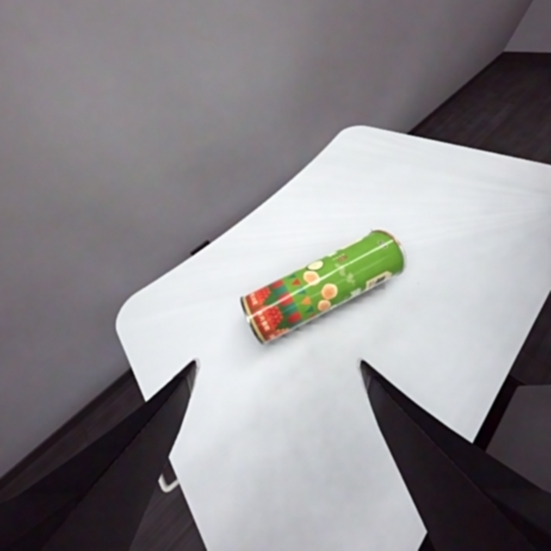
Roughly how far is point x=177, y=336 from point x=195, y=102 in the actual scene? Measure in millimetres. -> 573 millimetres
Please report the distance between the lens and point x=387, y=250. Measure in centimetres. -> 22.0 centimetres
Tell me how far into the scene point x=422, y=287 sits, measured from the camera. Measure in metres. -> 0.257 metres
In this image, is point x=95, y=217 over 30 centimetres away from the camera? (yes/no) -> yes
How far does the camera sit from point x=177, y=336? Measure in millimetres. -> 284 millimetres
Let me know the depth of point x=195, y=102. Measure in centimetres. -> 47.4 centimetres
